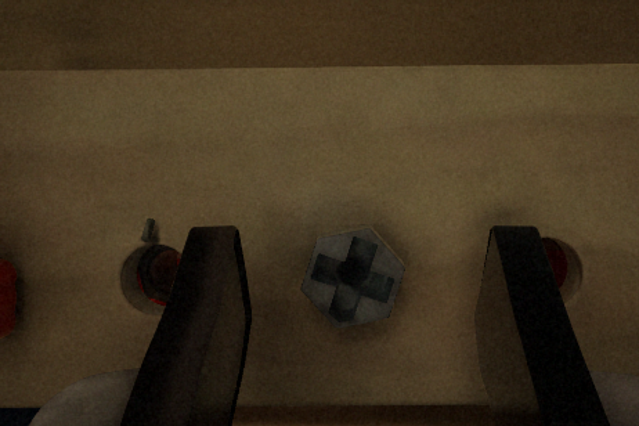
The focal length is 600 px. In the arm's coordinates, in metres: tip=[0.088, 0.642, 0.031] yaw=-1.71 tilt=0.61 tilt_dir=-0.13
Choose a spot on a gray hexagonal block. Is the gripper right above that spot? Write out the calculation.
Gray hexagonal block: at (358, 266)
Where the gripper would land: (361, 253)
Gap right in the image ≈ -0.001 m
Gap up in the image ≈ -0.003 m
Image right, in the arm's axes = (cos(yaw), sin(yaw)) = (cos(-1.71), sin(-1.71)) = (-0.139, -0.990)
Image up, in the arm's axes = (-sin(yaw), cos(yaw)) = (0.990, -0.139)
Move = gap right × image right + gap up × image up = -0.001 × (-0.139, -0.990) + (-0.003) × (0.990, -0.139) = (-0.003, 0.001) m
Target = tip + move = (0.088, 0.642) + (-0.003, 0.001) = (0.085, 0.643) m
Distance to move = √((-0.003)² + 0.001²) = 0.003 m
Lined up (within 0.02 m)? 0.003 < 0.02, so yes
